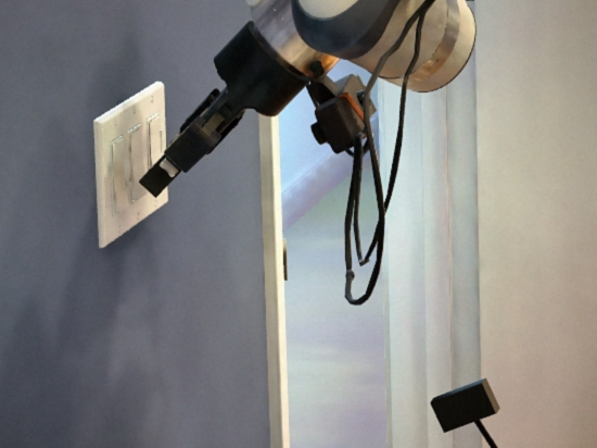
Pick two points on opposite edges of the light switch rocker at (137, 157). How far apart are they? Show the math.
Real span ≈ 6.0 cm
Edges: (136, 130), (140, 197)
Span in the image = √((140 - 136)² + (197 - 130)²) = 67 px
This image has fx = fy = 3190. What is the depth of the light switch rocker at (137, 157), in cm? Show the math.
Distance from the camera = focal length × real span / span in the image = 3190 × 6.0 / 67 = 285.7 cm
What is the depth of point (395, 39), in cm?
261.3
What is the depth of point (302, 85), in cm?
276.5
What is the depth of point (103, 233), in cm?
278.3
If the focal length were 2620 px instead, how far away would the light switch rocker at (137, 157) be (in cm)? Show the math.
Distance from the camera = focal length × real span / span in the image = 2620 × 6.0 / 67 = 234.6 cm
